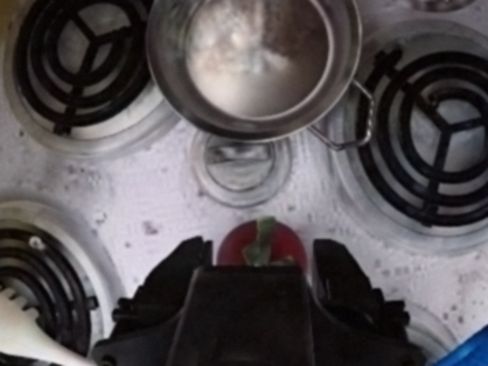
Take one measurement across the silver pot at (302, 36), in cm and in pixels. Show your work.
Real size: about 10.0 cm
Edges: (146, 46), (362, 41)
Apparent size = sqrt((362 - 146)^2 + (46 - 41)^2) = 216 px
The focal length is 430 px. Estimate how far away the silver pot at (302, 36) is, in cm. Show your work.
Depth = focal length * real size / apparent size = 430 * 10.0 / 216 = 19.9 cm
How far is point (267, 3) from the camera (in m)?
0.216
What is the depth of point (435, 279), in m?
0.223
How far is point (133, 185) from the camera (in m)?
0.227
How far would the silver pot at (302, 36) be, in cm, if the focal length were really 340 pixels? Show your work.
Depth = focal length * real size / apparent size = 340 * 10.0 / 216 = 15.7 cm
